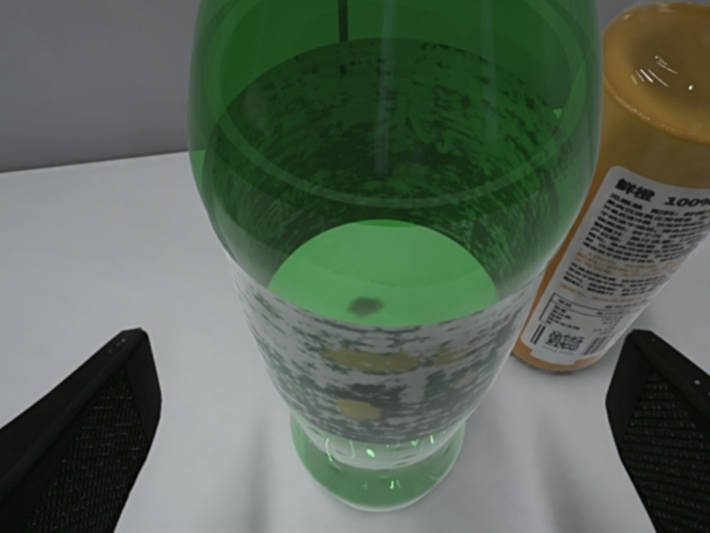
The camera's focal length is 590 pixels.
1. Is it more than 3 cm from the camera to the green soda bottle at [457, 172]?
yes
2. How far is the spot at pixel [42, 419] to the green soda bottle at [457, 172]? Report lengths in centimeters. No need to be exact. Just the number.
8
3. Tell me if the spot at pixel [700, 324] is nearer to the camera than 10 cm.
no
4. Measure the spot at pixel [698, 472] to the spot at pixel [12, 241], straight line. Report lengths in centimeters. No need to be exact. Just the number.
29
